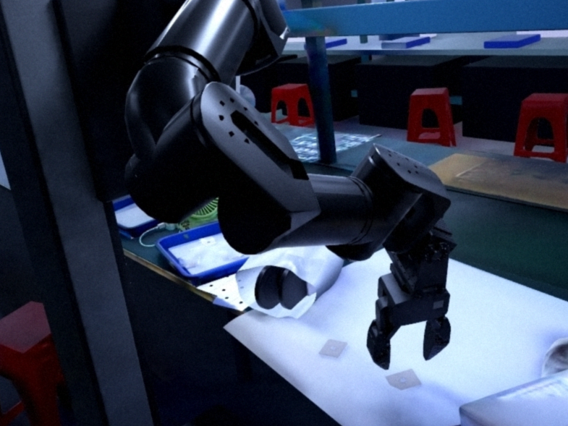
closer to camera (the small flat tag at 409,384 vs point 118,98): point 118,98
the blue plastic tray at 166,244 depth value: 145.6 centimeters
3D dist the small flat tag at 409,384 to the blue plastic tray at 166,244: 75.2 centimeters
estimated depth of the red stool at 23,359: 159.5 centimeters
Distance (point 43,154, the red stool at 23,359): 106.1 centimeters
